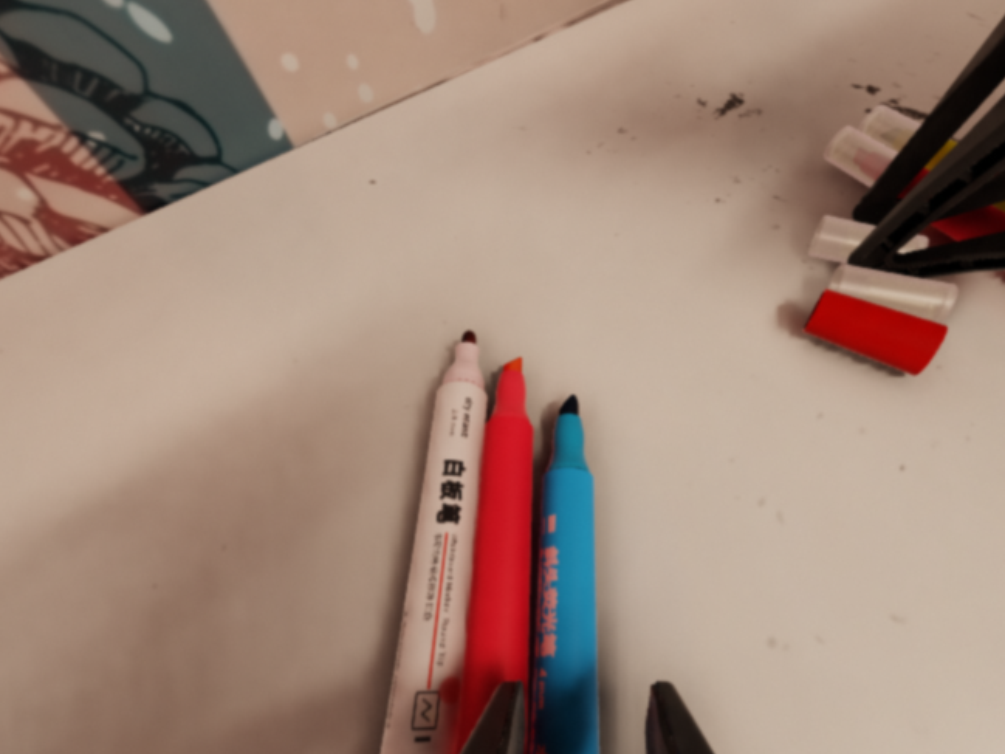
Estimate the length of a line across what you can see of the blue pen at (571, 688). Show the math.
True span ≈ 1.4 cm
Edge pixels: (533, 688), (597, 688)
Span in the image = 597 - 533 = 64 px
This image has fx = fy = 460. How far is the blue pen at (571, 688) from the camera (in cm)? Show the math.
Depth = focal length · true span / span in the image = 460 · 1.4 / 64 = 10.1 cm
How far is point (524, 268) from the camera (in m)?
0.189
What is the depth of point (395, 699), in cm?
10.0
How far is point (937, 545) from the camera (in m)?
0.128
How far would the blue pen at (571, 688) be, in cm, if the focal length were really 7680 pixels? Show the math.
Depth = focal length · true span / span in the image = 7680 · 1.4 / 64 = 168.0 cm
